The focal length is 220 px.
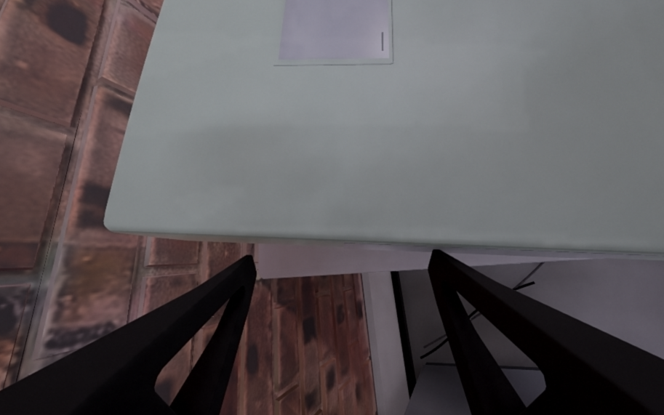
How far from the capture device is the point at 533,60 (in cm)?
9.8

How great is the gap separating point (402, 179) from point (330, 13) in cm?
9.2

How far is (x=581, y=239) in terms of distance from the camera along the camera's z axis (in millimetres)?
83

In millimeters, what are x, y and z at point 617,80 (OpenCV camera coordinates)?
(122, -55, 94)

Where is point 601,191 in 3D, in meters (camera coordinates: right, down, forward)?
(0.105, -0.006, 0.085)

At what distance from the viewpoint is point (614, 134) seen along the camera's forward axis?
0.089m

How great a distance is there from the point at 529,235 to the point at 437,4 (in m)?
0.115

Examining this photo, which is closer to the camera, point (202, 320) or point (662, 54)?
point (202, 320)

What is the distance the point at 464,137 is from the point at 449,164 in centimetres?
1.4

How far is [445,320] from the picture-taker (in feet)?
0.316

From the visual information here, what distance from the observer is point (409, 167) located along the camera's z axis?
9.1 cm

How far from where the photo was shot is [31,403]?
41mm

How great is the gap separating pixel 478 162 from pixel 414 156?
2.5cm

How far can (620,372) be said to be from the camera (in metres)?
0.041

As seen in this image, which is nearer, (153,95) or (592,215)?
(592,215)

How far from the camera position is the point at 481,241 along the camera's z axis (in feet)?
0.280

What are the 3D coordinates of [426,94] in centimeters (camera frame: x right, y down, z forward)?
(4.2, -5.0, 9.7)

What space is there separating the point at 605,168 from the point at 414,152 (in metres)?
0.074

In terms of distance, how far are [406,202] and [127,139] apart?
12.8 cm

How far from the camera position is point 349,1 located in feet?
0.366

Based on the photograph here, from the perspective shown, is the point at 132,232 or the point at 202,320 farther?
the point at 132,232
